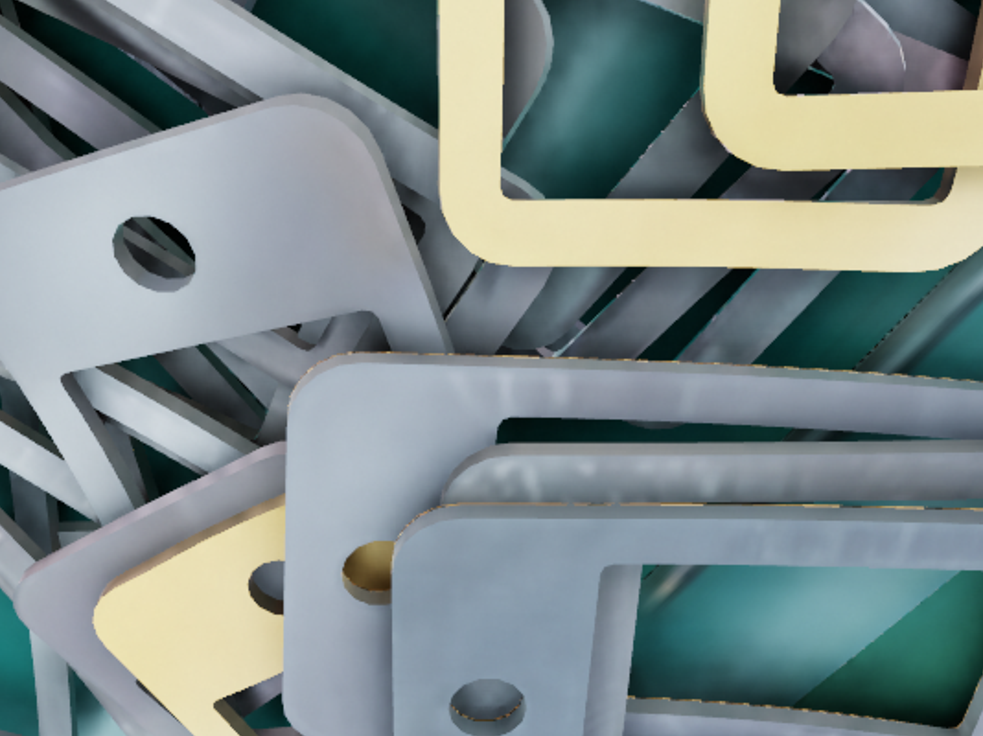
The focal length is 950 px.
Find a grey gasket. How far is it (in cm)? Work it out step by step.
Location: (764, 464)
Edge pixels: (768, 441), (768, 501)
Size in pixels = 501 - 441 = 60 px
Real size ~ 1.2 cm
Depth = focal length * real size / size in pixels = 950 * 1.2 / 60 = 19.0 cm
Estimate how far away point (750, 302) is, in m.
0.190
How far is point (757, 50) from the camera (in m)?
0.151
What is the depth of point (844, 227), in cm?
16.3
